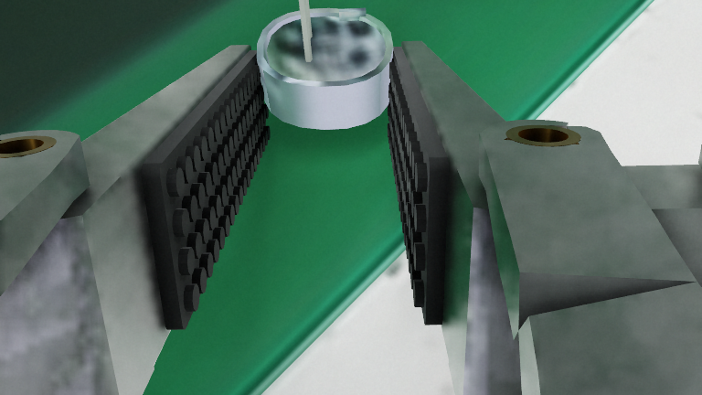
Prompt: Tell me how far it is between the spot at pixel (x=359, y=237) and the short grey cylinder at (x=280, y=96). Use inches.
Response: 1.4

Prompt: Would the short grey cylinder at (x=280, y=96) be farther from the viewpoint than the spot at pixel (x=524, y=81)? Write 1 for yes and 0 for no.
Response: 0

Prompt: Need depth of the spot at pixel (x=378, y=181) from the camera. Use inches.
Response: 5.6

Prompt: Is it more than 13 inches from the camera to the spot at pixel (x=345, y=147)? Write 1 for yes and 0 for no.
Response: 0

Prompt: what is distance of the spot at pixel (x=359, y=237) to the camera
Use inches.
Response: 5.3

Prompt: Checking: how far is the spot at pixel (x=284, y=327) from my camera right now, in inches?
Response: 4.8

